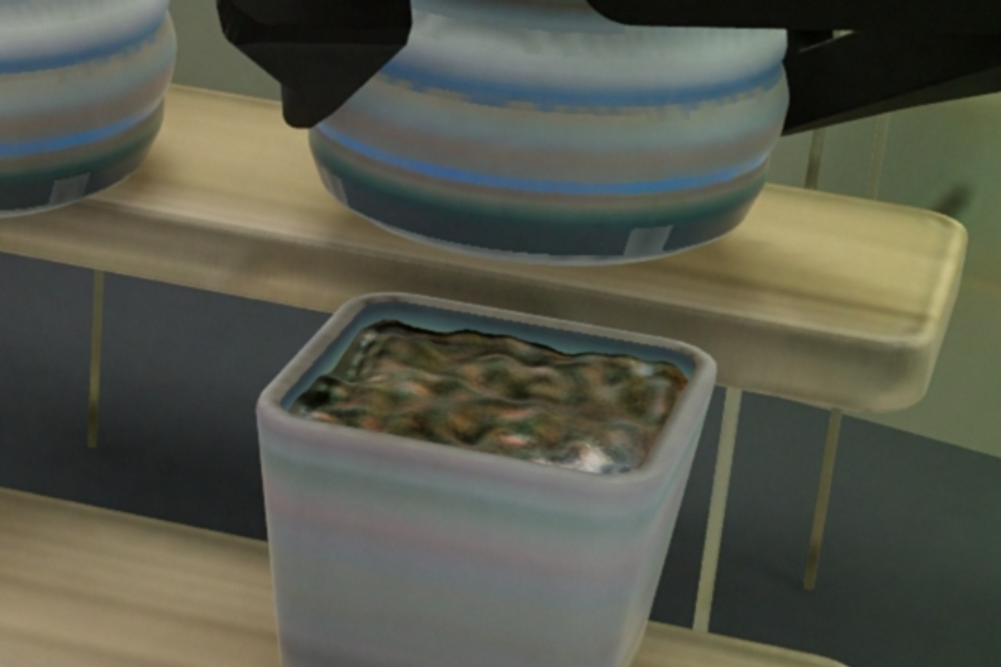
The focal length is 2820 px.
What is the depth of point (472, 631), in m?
0.338
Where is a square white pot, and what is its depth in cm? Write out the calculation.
Position in the image: (517, 437)
Endpoints: (263, 484), (661, 573)
Size in pixels = √((661 - 263)² + (573 - 484)²) = 408 px
True size ≈ 5.1 cm
Distance from the camera = focal length · true size / size in pixels = 2820 · 5.1 / 408 = 35.2 cm
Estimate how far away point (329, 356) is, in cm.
35.9
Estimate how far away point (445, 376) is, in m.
0.359
